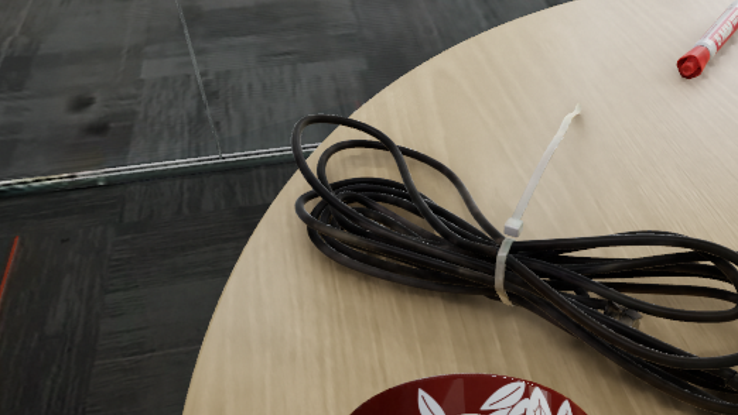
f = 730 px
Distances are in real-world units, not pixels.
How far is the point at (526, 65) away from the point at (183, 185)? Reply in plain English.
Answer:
Roughly 4.3 ft in a straight line.
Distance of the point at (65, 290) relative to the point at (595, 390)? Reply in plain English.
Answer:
It's about 4.5 ft.
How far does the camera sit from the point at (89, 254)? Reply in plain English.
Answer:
5.2 ft or so.
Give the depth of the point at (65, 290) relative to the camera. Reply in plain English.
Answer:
Looks like 4.9 ft.
